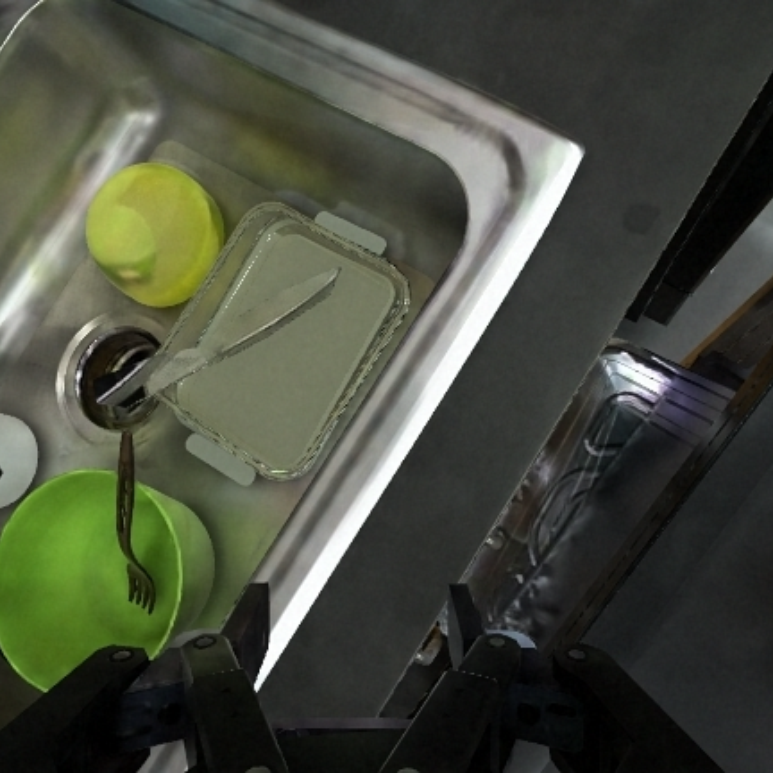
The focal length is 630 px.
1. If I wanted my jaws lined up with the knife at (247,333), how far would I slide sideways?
Roughly 96 millimetres to the left.
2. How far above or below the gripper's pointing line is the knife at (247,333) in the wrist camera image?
Nudge it 85 millimetres up.
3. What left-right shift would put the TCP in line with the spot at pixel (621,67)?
Roughly 135 millimetres to the right for the spot at pixel (621,67).
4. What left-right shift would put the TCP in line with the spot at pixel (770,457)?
Looks like 205 millimetres to the right.
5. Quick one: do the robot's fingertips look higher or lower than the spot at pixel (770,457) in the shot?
In the shot, the robot's fingertips appear lower than the spot at pixel (770,457).
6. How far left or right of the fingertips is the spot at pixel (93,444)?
Approximately 235 millimetres to the left.
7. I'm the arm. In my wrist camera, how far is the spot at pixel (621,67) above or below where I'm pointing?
The spot at pixel (621,67) is 230 millimetres up.
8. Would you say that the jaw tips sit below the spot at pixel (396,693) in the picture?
No.
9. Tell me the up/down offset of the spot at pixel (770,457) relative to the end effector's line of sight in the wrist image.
A correction of 24 millimetres up.
